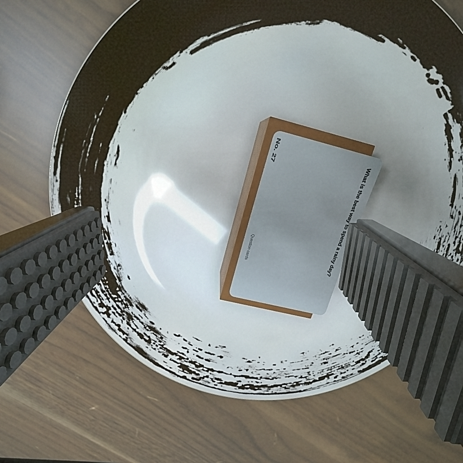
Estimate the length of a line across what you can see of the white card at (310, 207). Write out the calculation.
Actual size ~ 8.6 cm
Edge pixels: (282, 306), (329, 144)
Size in pixels = sqrt((329 - 282)**2 + (306 - 144)**2) = 169 px
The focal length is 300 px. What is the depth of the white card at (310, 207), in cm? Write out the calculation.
Depth = focal length * actual size / size in pixels = 300 * 8.6 / 169 = 15.3 cm
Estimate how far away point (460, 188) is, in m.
0.184
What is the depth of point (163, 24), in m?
0.152
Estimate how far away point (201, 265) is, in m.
0.199
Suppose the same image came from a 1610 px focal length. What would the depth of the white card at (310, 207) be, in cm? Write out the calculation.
Depth = focal length * actual size / size in pixels = 1610 * 8.6 / 169 = 81.9 cm
